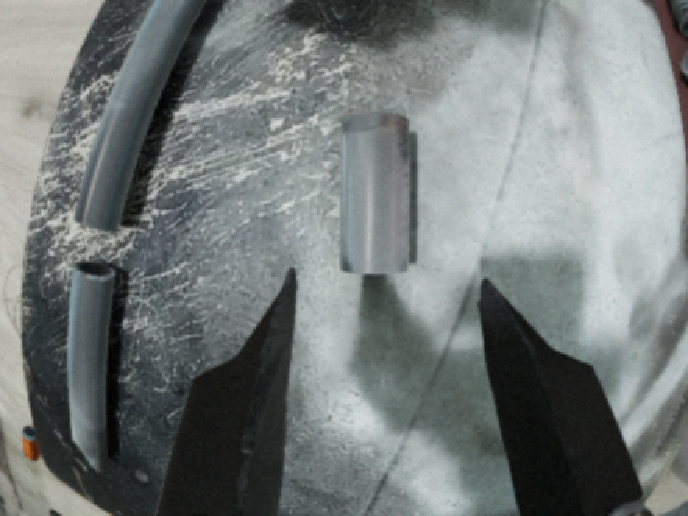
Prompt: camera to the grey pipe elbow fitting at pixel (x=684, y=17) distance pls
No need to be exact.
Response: The grey pipe elbow fitting at pixel (x=684, y=17) lies at roughly 0.10 m from the camera.

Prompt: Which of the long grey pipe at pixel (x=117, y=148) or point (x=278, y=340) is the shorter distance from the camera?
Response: Comparing the long grey pipe at pixel (x=117, y=148) with point (x=278, y=340), the nearer to the camera is point (x=278, y=340).

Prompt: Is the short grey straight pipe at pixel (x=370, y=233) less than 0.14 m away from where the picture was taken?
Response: yes

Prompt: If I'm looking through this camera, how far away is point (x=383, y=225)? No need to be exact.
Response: Along the camera's viewing axis, point (x=383, y=225) is 0.11 m out.

